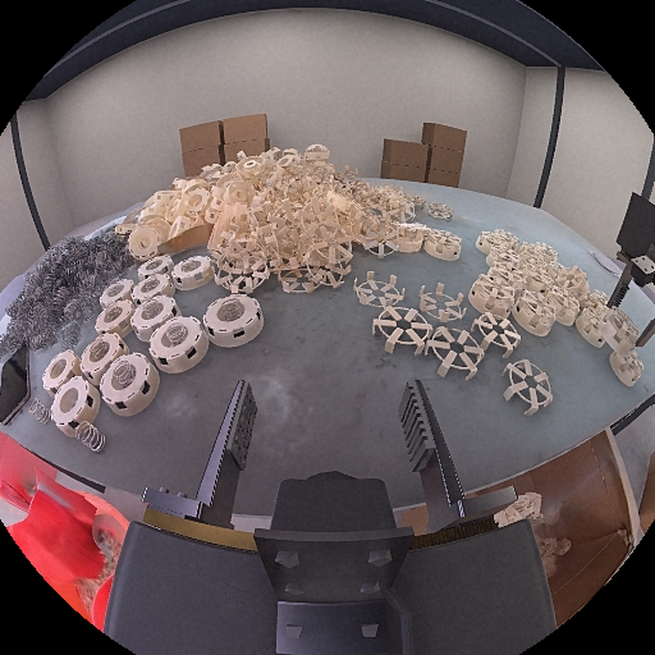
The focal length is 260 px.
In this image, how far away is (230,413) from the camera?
105 mm

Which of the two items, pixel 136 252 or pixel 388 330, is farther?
pixel 136 252

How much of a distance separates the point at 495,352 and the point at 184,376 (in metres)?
0.33

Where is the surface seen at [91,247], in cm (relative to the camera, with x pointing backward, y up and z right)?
(-37.5, 16.9, -50.0)

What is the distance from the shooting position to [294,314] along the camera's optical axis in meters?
0.29

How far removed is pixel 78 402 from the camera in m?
0.17

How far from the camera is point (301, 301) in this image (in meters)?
0.31

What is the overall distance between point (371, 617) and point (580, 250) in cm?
106.4

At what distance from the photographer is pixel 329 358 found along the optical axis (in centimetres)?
24.7

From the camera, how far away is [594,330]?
24.9 centimetres

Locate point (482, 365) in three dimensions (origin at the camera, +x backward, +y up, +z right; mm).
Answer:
(-238, -40, 163)

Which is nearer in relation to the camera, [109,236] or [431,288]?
[431,288]

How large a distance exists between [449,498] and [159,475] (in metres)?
0.20

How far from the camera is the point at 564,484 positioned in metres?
0.49

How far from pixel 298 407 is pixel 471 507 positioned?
0.532 ft

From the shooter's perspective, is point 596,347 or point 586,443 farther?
point 586,443

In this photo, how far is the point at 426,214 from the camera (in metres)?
0.57
